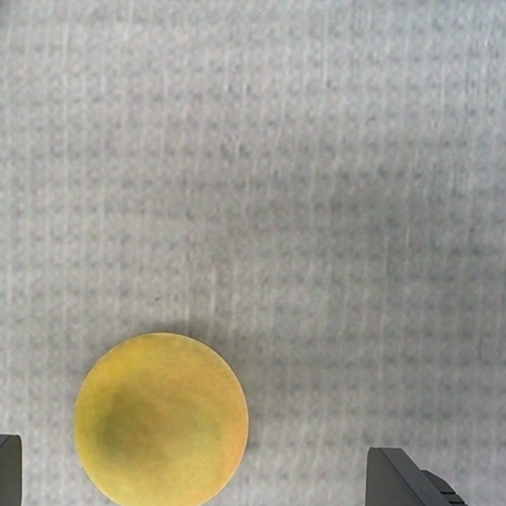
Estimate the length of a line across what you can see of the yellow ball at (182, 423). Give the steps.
Physical size ≈ 5.9 cm
Edges: (73, 423), (248, 423)
Size in pixels = 248 − 73 = 175 px
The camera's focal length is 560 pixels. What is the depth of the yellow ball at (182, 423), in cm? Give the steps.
Distance = focal length × physical size / size in pixels = 560 × 5.9 / 175 = 18.9 cm
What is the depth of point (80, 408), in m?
0.188
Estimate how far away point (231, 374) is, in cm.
19.6
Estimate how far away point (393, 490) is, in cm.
11.7
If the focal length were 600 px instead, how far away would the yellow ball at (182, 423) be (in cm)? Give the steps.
Distance = focal length × physical size / size in pixels = 600 × 5.9 / 175 = 20.2 cm
